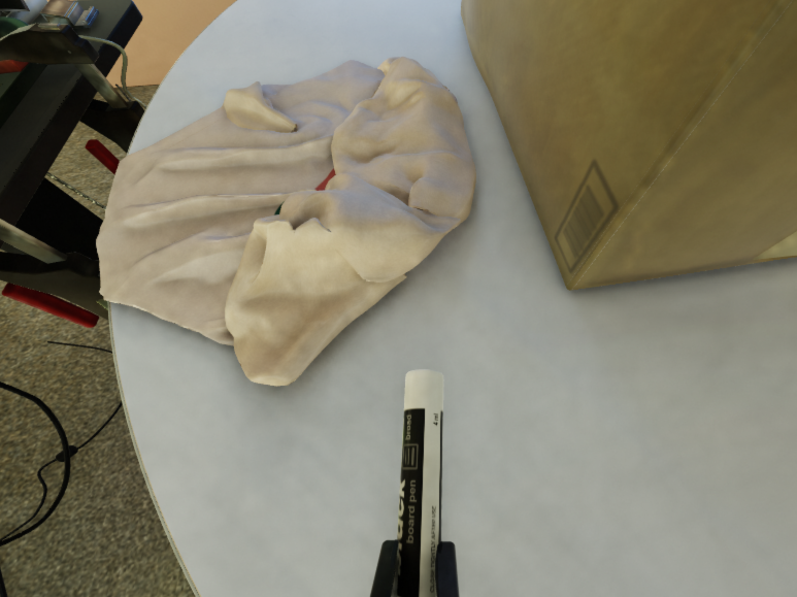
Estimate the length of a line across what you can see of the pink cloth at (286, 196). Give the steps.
Real span: about 34.1 cm
Edge pixels: (157, 316), (425, 68)
Span in pixels = sqrt((425 - 157)^2 + (316 - 68)^2) = 365 px
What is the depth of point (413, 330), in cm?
24.7
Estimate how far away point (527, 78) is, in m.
0.280
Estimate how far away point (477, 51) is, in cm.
39.7
